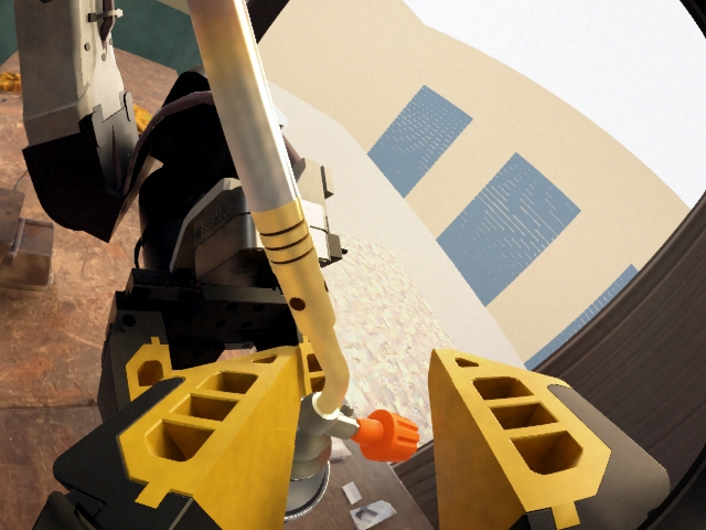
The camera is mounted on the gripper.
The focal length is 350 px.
[INFO] distance camera to the point at 204,400: 6.2 centimetres
[INFO] less depth (the pale grey scrap @ 368,512 vs the point at 151,237): the point at 151,237
[INFO] spatial distance the point at 141,209 to the pale grey scrap @ 368,512: 34.4 centimetres
[INFO] point-to-point distance the point at 204,400–the point at 85,498: 3.4 centimetres
[INFO] the point at 141,209 range from camera: 20.0 centimetres
